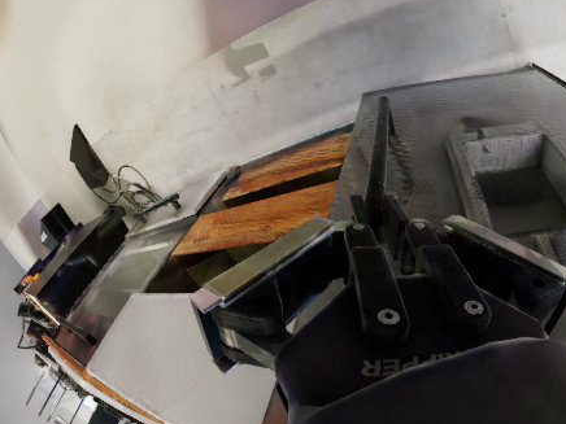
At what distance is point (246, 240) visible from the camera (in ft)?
1.292

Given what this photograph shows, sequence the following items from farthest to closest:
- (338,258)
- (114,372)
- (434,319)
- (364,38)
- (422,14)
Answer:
(364,38) → (422,14) → (114,372) → (338,258) → (434,319)

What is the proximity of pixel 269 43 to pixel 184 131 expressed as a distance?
324 millimetres

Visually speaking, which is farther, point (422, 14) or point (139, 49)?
point (139, 49)

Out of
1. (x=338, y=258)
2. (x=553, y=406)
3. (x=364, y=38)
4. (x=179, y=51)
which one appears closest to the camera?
(x=553, y=406)

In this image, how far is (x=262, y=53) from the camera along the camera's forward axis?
519 millimetres

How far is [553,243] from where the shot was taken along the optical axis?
0.111m

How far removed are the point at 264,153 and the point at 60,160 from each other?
0.988 metres

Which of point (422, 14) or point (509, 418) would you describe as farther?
point (422, 14)

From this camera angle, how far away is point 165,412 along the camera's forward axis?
0.665 feet

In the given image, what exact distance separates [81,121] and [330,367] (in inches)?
42.71

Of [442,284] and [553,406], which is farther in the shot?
[442,284]

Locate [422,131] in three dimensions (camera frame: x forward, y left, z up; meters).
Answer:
(0.286, -0.151, 0.087)

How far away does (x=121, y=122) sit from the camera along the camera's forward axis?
0.756 m

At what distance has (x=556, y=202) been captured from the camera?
0.165 m

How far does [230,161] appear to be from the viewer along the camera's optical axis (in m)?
0.720

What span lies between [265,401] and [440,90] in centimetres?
44.3

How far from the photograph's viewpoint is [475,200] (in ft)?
0.537

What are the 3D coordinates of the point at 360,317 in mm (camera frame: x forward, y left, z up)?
(78, -21, -30)

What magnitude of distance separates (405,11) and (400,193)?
1.250 feet

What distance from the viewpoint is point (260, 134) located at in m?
0.642

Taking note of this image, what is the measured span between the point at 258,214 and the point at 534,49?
571mm

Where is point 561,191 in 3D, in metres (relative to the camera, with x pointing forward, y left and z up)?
(0.163, -0.226, 0.012)
